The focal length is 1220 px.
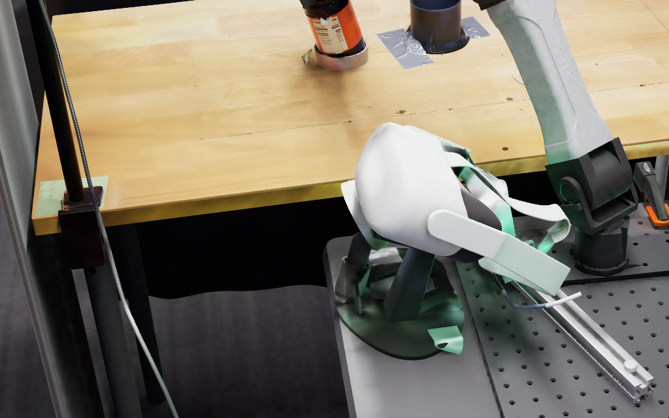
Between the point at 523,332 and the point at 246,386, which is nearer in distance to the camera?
the point at 523,332

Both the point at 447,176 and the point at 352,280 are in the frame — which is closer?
the point at 447,176

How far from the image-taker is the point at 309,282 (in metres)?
2.809

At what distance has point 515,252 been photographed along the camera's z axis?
1.271m

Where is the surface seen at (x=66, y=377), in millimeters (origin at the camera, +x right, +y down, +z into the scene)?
(-418, 264, 1908)

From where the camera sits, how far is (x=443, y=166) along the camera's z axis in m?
1.300

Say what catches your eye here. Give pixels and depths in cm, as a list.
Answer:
- dark grey holder [433, 33]: 189.4 cm
- tape roll [321, 62]: 187.7 cm
- white vr headset [452, 218]: 125.5 cm
- clamp [641, 176]: 155.9 cm

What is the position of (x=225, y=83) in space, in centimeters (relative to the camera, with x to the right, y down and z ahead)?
(-16.6, -19.0, 185.8)

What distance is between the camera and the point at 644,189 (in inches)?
61.46

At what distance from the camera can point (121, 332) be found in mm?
1800

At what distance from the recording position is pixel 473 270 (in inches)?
57.82

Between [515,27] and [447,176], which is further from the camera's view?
[515,27]

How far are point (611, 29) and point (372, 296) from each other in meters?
0.731

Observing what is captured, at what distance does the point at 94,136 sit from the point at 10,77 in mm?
149

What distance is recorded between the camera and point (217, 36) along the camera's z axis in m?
1.985

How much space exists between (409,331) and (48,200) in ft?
1.790

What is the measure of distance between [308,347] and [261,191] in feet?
3.498

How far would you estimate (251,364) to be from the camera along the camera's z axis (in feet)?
8.558
